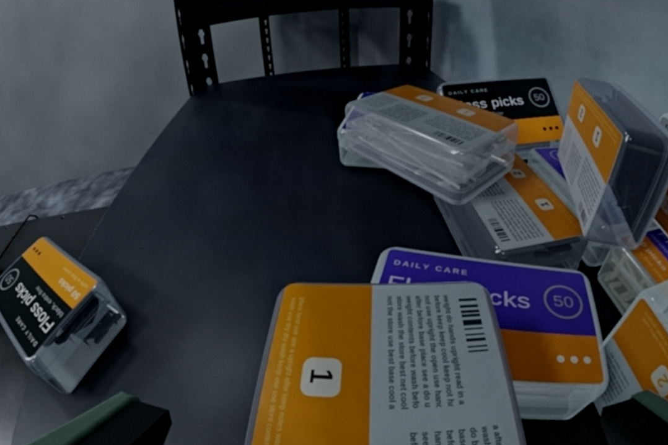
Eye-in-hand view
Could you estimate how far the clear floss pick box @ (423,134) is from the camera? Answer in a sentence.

The clear floss pick box @ (423,134) sits about 15.9 cm away.

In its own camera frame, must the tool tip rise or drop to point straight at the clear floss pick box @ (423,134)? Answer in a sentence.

It has to go up to point at the clear floss pick box @ (423,134).

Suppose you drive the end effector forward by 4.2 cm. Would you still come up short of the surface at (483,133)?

Yes

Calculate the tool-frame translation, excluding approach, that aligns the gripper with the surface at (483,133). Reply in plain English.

Needs 4.7 cm right and 8.3 cm up to point at the surface at (483,133).

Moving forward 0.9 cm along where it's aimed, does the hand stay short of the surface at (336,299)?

Yes

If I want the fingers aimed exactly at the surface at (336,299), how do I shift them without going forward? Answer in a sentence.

The offset is 1.2 cm left and 2.4 cm up.

